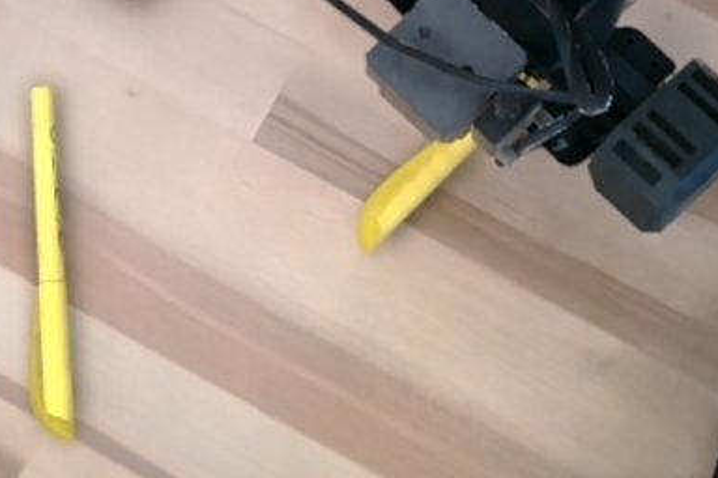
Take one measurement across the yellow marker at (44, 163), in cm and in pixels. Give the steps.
Actual size ≈ 7.8 cm
Endpoints: (40, 86), (52, 281)
Size in the image = √((52 − 40)² + (281 − 86)²) = 195 px
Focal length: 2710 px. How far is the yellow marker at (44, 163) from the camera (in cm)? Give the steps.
Distance = focal length × actual size / size in the image = 2710 × 7.8 / 195 = 108.4 cm
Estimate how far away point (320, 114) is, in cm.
106.5
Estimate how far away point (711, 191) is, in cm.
105.6
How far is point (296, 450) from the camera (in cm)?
103.1
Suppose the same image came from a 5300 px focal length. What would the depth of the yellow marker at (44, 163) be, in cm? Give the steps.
Distance = focal length × actual size / size in the image = 5300 × 7.8 / 195 = 212.0 cm
